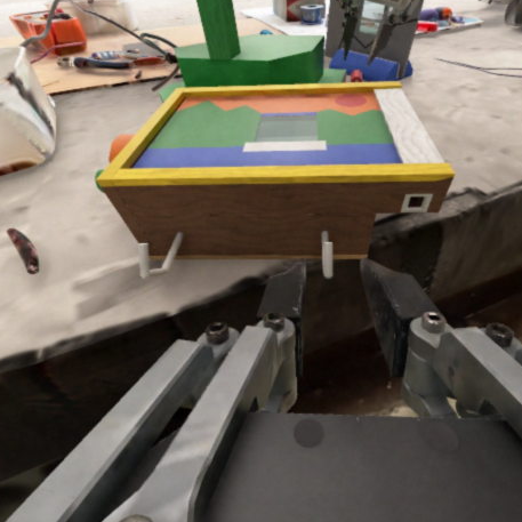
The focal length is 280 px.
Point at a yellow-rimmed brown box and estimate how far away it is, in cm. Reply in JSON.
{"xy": [345, 216], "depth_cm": 15.8}
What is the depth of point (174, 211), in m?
0.159
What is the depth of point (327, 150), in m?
0.167
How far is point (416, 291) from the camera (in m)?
0.087
